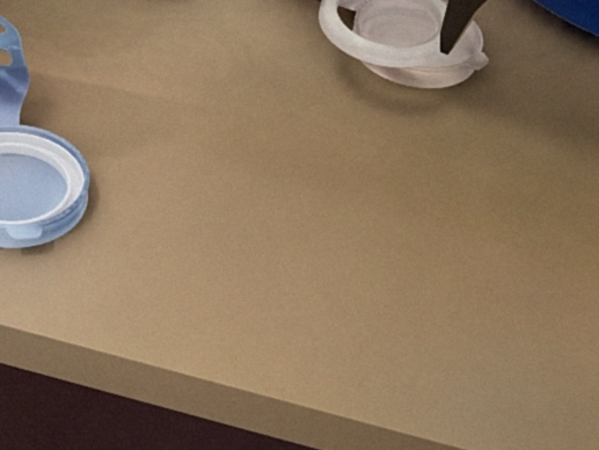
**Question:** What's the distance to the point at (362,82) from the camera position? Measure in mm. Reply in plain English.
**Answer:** Maybe 646 millimetres.

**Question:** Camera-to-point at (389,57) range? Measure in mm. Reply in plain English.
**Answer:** Depth: 595 millimetres.

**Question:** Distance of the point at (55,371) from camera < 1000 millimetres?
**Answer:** yes

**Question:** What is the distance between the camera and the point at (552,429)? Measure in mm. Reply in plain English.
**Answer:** 512 millimetres from the camera.

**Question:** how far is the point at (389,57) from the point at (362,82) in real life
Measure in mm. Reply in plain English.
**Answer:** About 52 millimetres, straight-line.

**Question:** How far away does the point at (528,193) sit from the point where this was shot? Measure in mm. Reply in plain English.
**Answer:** 607 millimetres or so.

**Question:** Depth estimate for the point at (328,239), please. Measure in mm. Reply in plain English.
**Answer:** 566 millimetres, roughly.

